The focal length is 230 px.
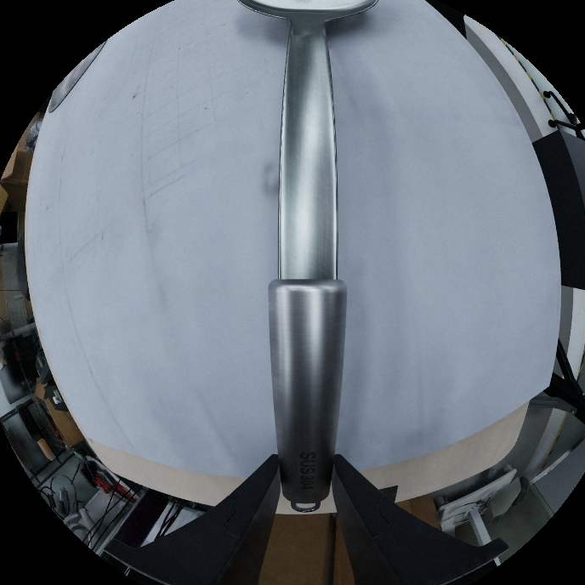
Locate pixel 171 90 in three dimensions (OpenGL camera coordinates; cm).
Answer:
(-8.3, 13.5, -9.3)

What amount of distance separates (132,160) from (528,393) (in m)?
0.313

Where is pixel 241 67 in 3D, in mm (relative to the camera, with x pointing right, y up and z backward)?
(-33, 134, -85)

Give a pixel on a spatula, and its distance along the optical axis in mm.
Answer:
(313, 404), 61 mm

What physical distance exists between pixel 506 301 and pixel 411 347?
0.064 metres

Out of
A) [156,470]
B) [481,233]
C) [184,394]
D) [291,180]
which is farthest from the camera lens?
[156,470]

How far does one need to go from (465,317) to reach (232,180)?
0.432 feet

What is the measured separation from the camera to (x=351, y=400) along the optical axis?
0.338ft

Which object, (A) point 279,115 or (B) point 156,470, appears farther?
(B) point 156,470

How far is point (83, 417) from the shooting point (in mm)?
160

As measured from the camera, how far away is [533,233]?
0.073 m

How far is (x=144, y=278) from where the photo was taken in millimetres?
112

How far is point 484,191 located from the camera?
0.254 ft

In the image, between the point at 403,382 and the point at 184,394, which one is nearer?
the point at 403,382

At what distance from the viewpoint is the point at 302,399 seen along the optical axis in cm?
6.1

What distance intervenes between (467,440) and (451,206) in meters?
0.178

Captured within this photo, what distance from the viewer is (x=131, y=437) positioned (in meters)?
0.142

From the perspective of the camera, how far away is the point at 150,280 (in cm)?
11.1
